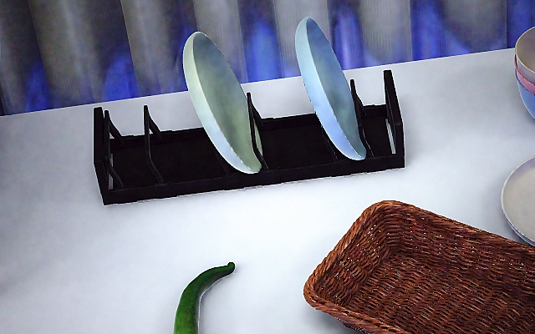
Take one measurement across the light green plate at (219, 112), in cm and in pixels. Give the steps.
True size ≈ 18.8 cm
Opposite edges: (189, 36), (253, 173)
Size in pixels = √((253 - 189)² + (173 - 36)²) = 151 px
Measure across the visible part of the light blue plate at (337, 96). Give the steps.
True size ≈ 18.6 cm
Opposite edges: (300, 21), (356, 160)
Size in pixels = √((356 - 300)² + (160 - 21)²) = 150 px
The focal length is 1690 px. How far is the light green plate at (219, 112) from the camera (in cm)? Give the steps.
Depth = focal length × true size / size in pixels = 1690 × 18.8 / 151 = 210.4 cm
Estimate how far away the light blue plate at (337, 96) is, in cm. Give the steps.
Depth = focal length × true size / size in pixels = 1690 × 18.6 / 150 = 209.6 cm
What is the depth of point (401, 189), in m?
2.13
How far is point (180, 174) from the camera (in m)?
2.19
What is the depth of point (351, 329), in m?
1.96
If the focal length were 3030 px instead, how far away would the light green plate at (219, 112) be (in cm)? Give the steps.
Depth = focal length × true size / size in pixels = 3030 × 18.8 / 151 = 377.2 cm
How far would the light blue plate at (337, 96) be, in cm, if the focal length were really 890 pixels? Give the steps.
Depth = focal length × true size / size in pixels = 890 × 18.6 / 150 = 110.4 cm
